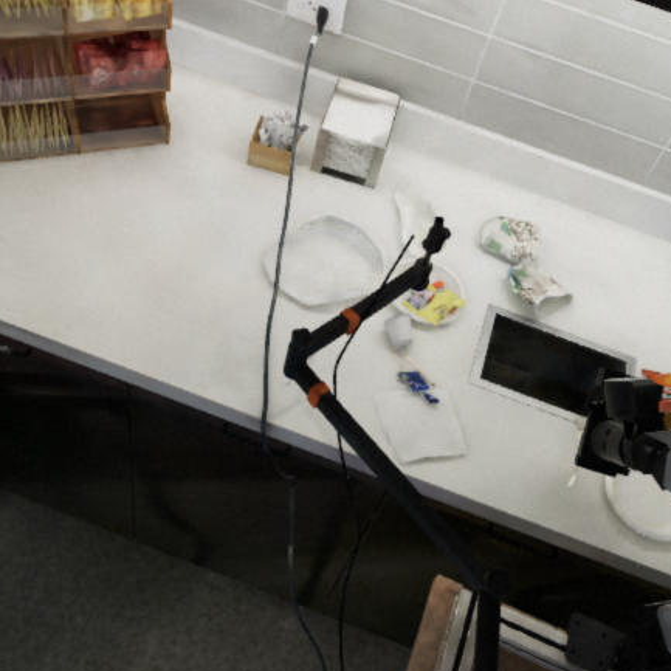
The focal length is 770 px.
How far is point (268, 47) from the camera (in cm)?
162.2
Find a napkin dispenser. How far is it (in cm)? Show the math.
Location: (357, 115)
Endpoints: (340, 179), (369, 85)
Size in pixels = √((369 - 340)² + (179 - 85)²) = 98 px
Physical size ≈ 19.9 cm
Distance from the camera = focal length × physical size / size in pixels = 770 × 19.9 / 98 = 156.4 cm
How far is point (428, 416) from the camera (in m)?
1.249
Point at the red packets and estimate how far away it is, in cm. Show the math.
Location: (99, 53)
Endpoints: (74, 55), (162, 48)
Size in pixels = √((162 - 74)² + (55 - 48)²) = 88 px
Physical size ≈ 15.1 cm
Distance from the camera = focal length × physical size / size in pixels = 770 × 15.1 / 88 = 132.1 cm
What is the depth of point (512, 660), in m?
1.081
